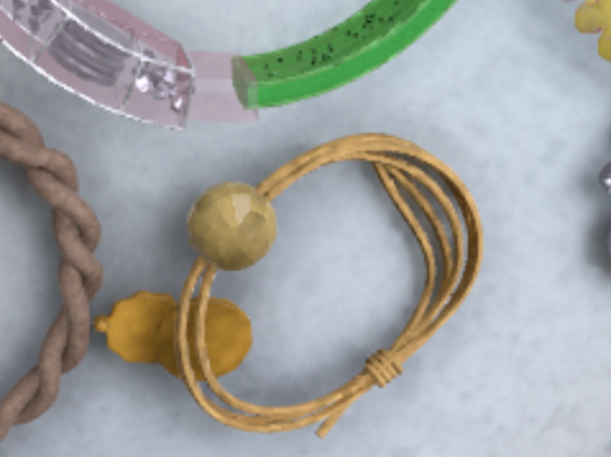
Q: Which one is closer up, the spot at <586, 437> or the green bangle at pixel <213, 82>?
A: The nearer one is the green bangle at pixel <213, 82>.
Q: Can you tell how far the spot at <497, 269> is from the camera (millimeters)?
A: The depth is 155 millimeters.
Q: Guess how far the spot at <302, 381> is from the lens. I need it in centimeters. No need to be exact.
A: 16 centimeters, roughly.
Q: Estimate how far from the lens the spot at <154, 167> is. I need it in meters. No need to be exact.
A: The depth is 0.13 meters.
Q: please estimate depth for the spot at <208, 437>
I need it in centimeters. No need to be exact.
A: Roughly 16 centimeters from the viewpoint.
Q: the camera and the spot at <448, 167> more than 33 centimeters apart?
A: No.
